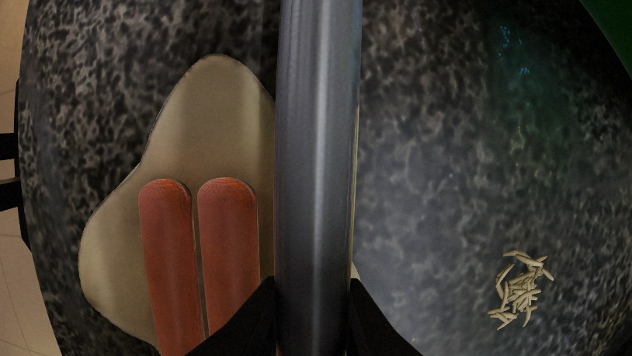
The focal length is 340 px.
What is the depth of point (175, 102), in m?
0.133
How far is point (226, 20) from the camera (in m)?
0.130
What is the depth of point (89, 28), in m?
0.125
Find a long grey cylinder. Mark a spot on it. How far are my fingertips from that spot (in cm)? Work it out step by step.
Where the fingertips would meet: pixel (312, 290), depth ≈ 10.9 cm
Long grey cylinder: pixel (333, 103), depth ≈ 8.1 cm
Ahead = object depth - fingertip depth = 8.1 - 10.9 = -2.8 cm
Right of the fingertips ≈ 0.7 cm
Down from the fingertips ≈ -5.4 cm
Distance = √(ahead² + right² + down²) = √((-2.8)² + 0.7² + (-5.4)²) = 6.1 cm
